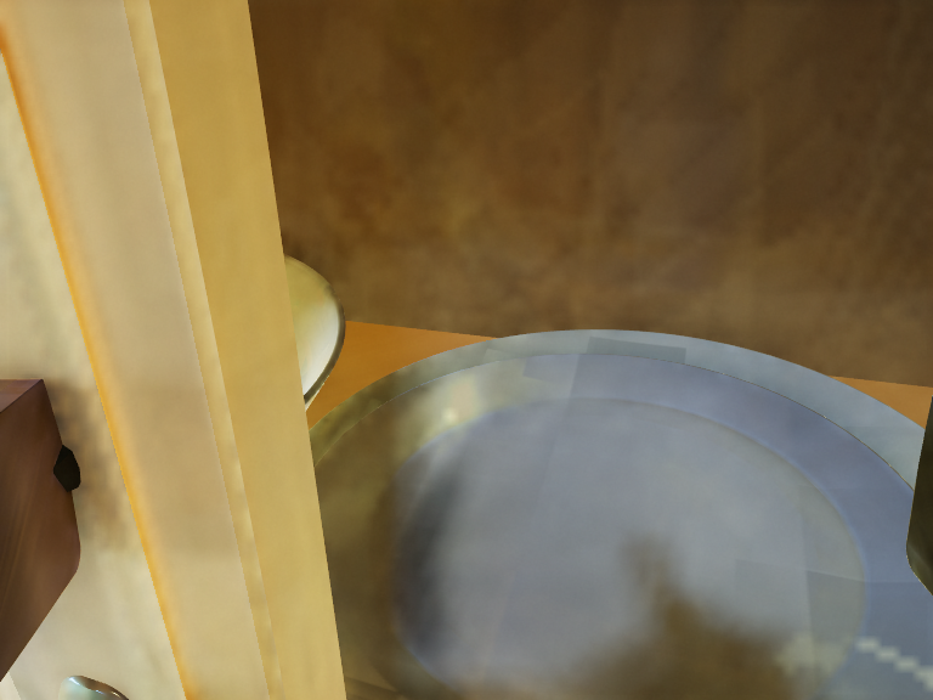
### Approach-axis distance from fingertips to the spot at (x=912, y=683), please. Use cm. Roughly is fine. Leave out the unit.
10

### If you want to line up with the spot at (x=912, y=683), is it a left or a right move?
right

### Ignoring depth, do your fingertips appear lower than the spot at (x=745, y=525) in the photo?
no

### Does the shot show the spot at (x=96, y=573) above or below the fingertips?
below

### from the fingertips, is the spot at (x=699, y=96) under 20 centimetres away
no

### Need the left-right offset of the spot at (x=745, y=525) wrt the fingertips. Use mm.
94 to the right

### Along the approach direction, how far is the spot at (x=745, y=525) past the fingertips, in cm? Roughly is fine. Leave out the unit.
17

